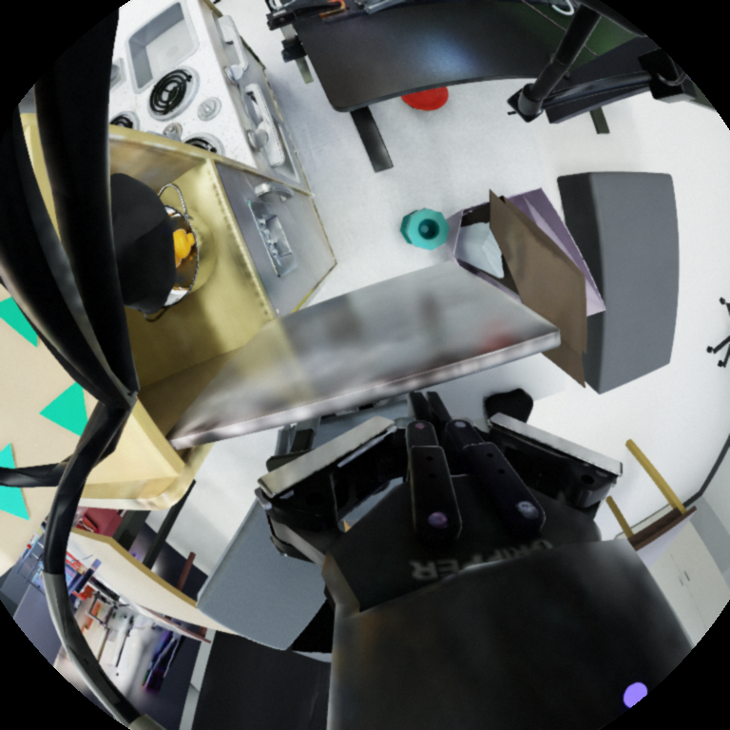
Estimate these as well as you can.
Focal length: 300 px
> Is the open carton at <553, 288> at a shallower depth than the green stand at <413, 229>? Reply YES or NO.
YES
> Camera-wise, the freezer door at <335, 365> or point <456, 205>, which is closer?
The freezer door at <335, 365> is the nearer one.
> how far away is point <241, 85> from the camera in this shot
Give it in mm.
That's 429 mm.
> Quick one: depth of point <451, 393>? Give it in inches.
Looks like 51.2 in.
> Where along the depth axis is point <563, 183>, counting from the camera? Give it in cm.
Estimated at 81.6 cm.
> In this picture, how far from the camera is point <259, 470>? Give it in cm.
About 156.4 cm from the camera.
